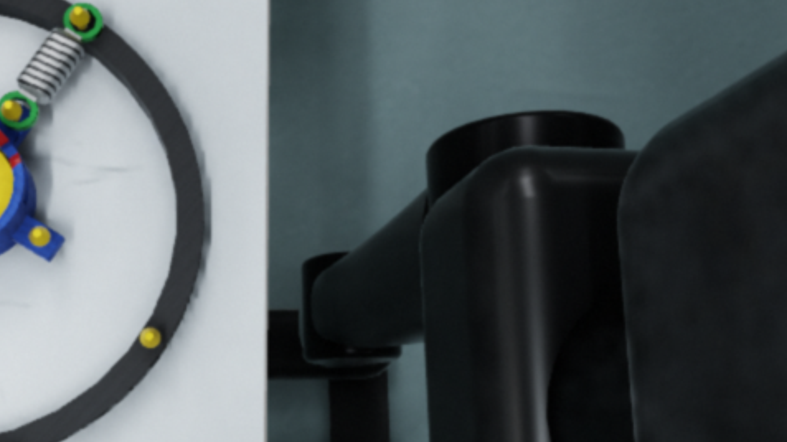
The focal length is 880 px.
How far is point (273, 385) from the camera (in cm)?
116.4
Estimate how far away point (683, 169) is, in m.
0.261
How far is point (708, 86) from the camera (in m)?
1.325
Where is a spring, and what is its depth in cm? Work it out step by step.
Pixel: (51, 51)
Endpoints: (6, 126), (95, 7)
Size in pixels = √((95 - 6)² + (126 - 7)²) = 149 px
True size ≈ 7.1 cm
Depth = focal length × true size / size in pixels = 880 × 7.1 / 149 = 41.9 cm
